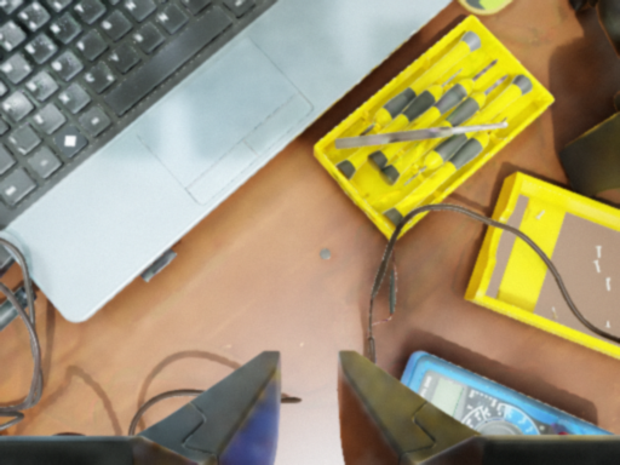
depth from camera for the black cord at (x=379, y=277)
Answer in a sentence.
The camera is 267 millimeters from the black cord at (x=379, y=277).
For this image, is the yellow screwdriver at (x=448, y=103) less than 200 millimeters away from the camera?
No
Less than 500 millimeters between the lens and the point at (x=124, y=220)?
Yes
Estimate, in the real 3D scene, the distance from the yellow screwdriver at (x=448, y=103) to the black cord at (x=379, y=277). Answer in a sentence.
I get 121 millimeters.
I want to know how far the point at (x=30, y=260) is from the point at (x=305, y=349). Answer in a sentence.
They're about 170 millimeters apart.
